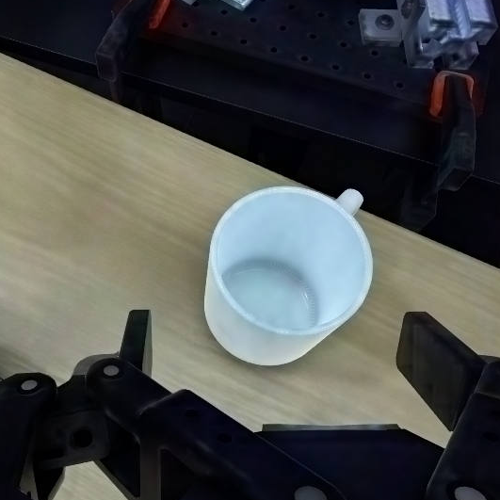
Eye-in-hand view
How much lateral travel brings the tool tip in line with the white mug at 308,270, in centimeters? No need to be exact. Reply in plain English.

The left/right gap between the gripper fingers and the white mug at 308,270 measures 5 centimeters right.

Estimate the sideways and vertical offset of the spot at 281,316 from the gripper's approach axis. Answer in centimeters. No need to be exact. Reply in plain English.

In the end effector's frame, pointing the fingers straight at the spot at 281,316 calls for a shift of 3 centimeters right and 5 centimeters down.

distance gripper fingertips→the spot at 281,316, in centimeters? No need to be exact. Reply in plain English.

The distance separating the spot at 281,316 from the fingertips is 13 centimeters.

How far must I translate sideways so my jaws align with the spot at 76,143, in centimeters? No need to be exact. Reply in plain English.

Relative to the jaws, the side-to-side position of the spot at 76,143 is 11 centimeters left.

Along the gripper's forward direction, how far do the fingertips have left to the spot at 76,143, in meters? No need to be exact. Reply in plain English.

The fingertips would come level with the spot at 76,143 after a forward move of 0.21 meters.

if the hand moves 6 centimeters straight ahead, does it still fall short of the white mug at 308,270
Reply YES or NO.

YES

